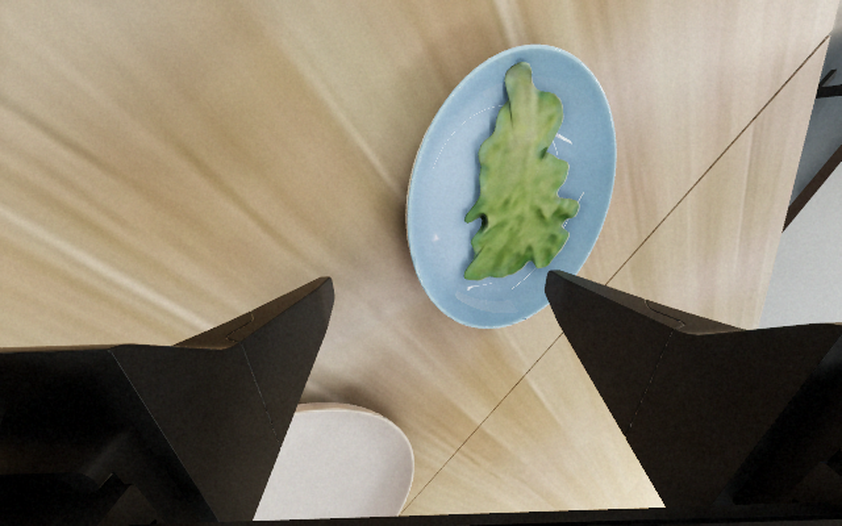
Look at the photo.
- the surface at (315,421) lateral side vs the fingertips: left
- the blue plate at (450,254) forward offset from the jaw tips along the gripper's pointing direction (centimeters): 10
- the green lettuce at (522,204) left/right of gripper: right
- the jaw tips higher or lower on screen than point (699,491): higher
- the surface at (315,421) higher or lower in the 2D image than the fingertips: lower
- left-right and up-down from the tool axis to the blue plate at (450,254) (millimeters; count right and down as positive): [17, 29]
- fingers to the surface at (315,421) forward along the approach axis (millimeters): 43
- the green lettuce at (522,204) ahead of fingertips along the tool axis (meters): 0.12
